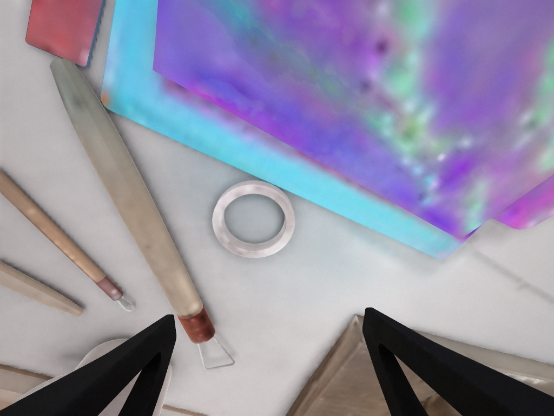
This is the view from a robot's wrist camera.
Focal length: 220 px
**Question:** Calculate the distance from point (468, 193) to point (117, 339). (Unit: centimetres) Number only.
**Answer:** 33.6

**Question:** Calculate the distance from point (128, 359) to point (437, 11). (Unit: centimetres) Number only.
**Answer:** 20.4

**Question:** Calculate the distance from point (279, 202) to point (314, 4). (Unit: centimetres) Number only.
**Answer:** 11.3

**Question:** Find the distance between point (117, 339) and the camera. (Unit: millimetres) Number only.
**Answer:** 223

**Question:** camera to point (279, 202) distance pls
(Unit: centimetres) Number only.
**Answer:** 16.4

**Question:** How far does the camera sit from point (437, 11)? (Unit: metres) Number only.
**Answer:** 0.117

